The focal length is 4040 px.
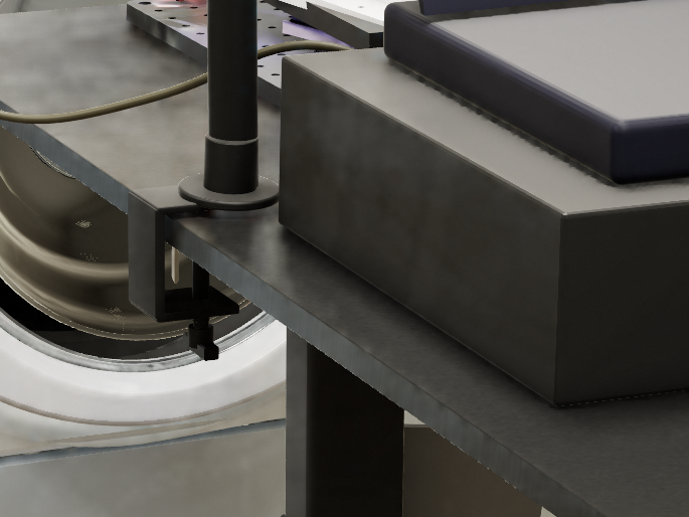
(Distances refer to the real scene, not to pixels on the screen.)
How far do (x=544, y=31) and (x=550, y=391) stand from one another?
273 millimetres

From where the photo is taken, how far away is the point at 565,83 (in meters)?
2.004

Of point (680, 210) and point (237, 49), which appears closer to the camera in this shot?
point (680, 210)

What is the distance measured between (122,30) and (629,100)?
79.0 cm

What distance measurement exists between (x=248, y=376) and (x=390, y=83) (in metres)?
1.099

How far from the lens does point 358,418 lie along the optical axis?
2.800 m

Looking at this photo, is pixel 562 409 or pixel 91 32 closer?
pixel 562 409

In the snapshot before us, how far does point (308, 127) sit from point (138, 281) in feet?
0.520

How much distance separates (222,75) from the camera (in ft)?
7.345

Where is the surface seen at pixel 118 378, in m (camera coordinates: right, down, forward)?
(-0.178, 0.095, 3.182)

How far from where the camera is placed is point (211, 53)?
223.9 cm

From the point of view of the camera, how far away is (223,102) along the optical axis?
224.3 cm

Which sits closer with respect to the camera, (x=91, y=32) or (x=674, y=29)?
(x=674, y=29)

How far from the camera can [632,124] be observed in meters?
1.931

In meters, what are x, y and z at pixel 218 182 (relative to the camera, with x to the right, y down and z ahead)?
(-0.070, -0.042, 2.250)

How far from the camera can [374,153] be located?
2092 millimetres

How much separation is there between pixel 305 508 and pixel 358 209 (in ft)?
2.349

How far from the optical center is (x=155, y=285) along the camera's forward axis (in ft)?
7.367

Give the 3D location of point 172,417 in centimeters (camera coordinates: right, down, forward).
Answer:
(-13.6, 12.6, 319.4)

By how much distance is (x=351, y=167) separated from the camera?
212.3cm

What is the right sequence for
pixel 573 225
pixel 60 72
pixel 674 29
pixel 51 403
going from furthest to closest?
pixel 51 403
pixel 60 72
pixel 674 29
pixel 573 225

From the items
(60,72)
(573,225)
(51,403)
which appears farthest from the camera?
(51,403)

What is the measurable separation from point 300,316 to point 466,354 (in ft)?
0.378
